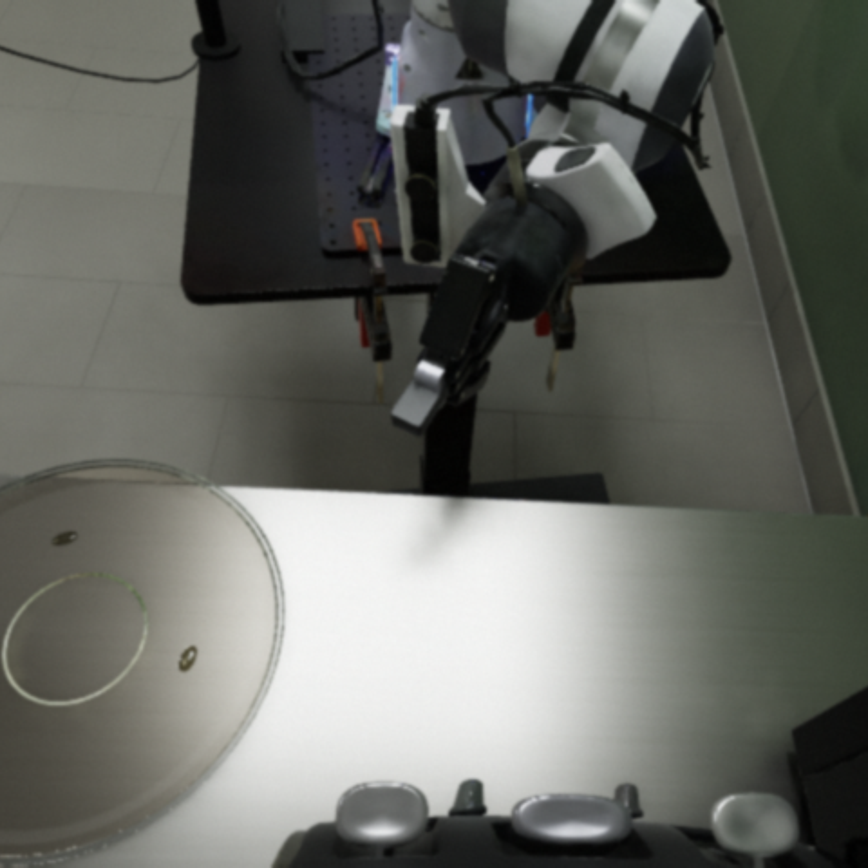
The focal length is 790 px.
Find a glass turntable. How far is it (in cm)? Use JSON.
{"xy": [89, 660], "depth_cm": 50.6}
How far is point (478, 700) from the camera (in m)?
0.52
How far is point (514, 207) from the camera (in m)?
0.53
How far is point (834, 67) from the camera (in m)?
1.66
